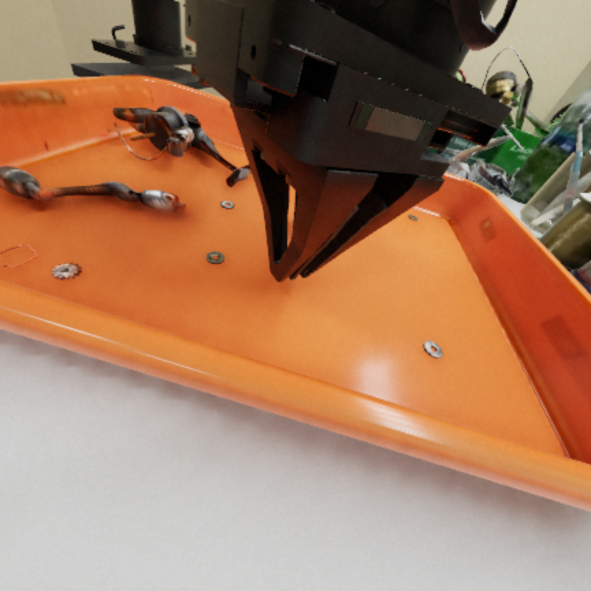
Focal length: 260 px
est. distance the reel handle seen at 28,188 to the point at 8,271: 6 cm
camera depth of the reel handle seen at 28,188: 15 cm
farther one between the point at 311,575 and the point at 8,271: The point at 8,271
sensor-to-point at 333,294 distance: 17 cm
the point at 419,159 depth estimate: 8 cm
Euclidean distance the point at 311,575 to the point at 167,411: 7 cm
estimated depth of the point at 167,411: 10 cm
